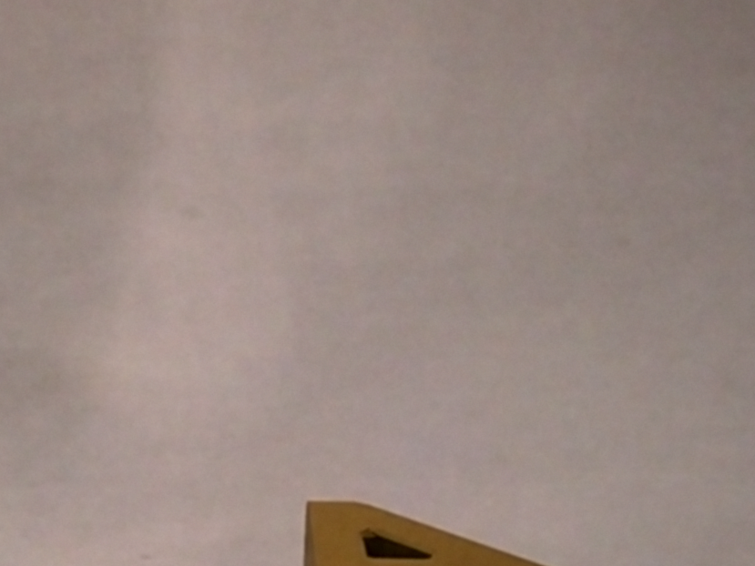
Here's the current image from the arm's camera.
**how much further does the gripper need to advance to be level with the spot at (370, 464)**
Roughly 7.3 cm.

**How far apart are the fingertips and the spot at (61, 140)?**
Roughly 6.0 cm.

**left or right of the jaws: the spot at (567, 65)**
Right.

